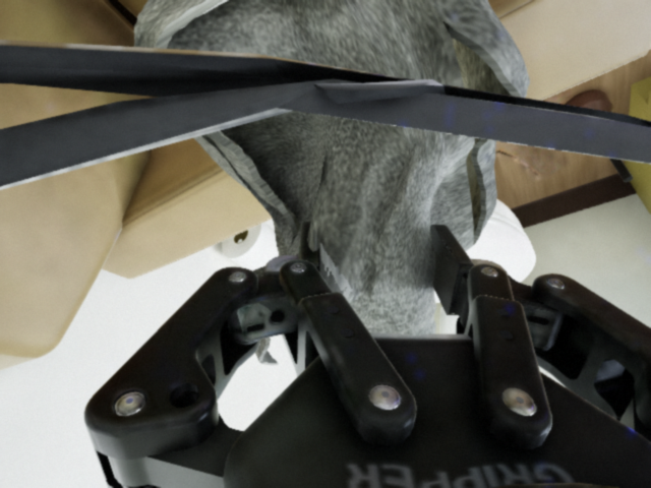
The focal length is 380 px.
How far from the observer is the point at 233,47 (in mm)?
128

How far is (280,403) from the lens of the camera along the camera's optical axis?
78 mm

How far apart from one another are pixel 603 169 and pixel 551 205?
21.4 centimetres

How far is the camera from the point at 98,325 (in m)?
0.604

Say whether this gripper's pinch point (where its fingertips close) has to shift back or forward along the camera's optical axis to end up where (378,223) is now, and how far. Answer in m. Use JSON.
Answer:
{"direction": "back", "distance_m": 0.031}

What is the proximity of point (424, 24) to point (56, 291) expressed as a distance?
462mm

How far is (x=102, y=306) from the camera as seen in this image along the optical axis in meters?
0.619

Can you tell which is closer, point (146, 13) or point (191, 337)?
point (191, 337)

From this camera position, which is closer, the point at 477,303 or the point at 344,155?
the point at 477,303

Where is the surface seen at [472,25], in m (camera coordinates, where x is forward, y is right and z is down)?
(0.121, 0.047, -0.070)

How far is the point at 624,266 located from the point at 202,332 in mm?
1634

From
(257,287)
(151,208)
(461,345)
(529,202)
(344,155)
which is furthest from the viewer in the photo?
(529,202)

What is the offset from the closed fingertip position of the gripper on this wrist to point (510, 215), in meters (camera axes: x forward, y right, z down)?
(0.818, 0.458, -0.074)

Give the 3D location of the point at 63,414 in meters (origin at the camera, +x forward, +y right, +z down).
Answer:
(0.524, -0.360, 0.234)

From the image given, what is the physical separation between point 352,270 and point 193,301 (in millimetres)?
62

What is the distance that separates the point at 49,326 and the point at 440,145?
47.0 cm

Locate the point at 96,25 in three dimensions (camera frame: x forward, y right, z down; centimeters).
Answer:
(48.5, -29.2, -27.8)

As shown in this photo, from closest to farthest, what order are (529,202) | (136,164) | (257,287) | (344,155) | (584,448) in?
(584,448), (257,287), (344,155), (136,164), (529,202)

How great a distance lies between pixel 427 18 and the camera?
12.2cm

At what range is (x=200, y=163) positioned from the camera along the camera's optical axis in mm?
431

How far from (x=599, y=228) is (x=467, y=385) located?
1672mm

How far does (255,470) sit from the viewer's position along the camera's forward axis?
6.5 cm

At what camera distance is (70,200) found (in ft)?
1.384

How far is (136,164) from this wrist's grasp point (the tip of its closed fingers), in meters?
0.446

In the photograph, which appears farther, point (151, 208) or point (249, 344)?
point (151, 208)

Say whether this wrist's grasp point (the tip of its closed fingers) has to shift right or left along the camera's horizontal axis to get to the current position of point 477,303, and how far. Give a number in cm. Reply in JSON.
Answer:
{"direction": "right", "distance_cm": 2.0}

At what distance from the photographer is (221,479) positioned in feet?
0.228
